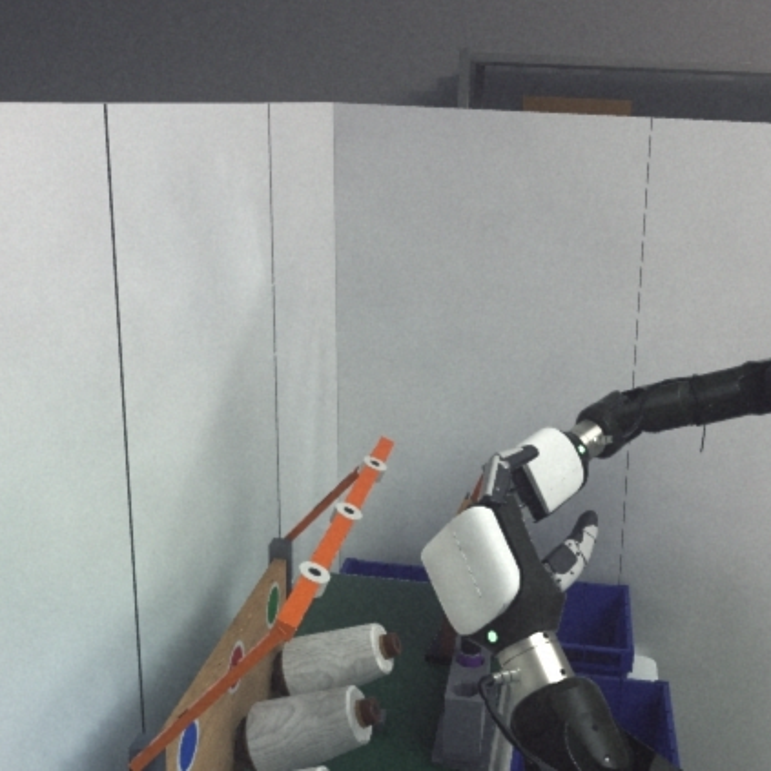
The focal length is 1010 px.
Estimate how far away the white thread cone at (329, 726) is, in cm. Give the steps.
True size ~ 13.3 cm
Edge pixels: (242, 741), (380, 718)
Apparent size = sqrt((380 - 242)**2 + (741 - 718)**2) = 140 px
Distance = focal length * true size / apparent size = 1010 * 13.3 / 140 = 96.0 cm
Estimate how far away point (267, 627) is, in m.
1.081
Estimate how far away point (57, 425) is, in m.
0.854
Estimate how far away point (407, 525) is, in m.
1.785
